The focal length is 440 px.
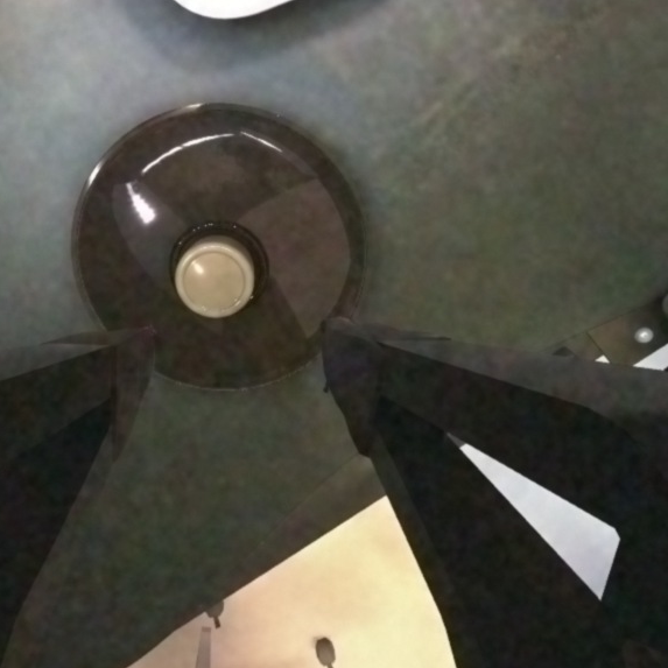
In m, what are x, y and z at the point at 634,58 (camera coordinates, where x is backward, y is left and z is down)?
(-0.159, -0.096, -0.094)

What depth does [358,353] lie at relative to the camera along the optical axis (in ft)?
0.298

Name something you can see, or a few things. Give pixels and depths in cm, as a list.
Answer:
- dark pot lid [293,230]: 15.0 cm

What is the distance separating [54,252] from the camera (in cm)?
15.3

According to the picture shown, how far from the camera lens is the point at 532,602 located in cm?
7.3

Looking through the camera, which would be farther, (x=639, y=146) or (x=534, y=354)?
(x=639, y=146)

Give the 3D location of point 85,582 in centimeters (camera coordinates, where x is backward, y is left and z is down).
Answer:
(-22.5, 13.0, 12.3)

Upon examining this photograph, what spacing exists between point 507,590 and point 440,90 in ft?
0.470

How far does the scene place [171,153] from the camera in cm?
13.2

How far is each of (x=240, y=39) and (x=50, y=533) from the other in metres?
0.149

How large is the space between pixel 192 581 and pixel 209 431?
3.36 inches

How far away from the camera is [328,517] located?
0.226m

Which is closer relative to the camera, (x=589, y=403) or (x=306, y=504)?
(x=589, y=403)

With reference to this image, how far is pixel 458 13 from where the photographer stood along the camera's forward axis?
14.3 cm

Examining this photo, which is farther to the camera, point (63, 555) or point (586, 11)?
point (586, 11)

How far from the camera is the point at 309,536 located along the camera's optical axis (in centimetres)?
23.0

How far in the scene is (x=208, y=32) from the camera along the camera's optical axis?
0.427 feet

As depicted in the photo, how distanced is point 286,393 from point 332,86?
0.403 feet
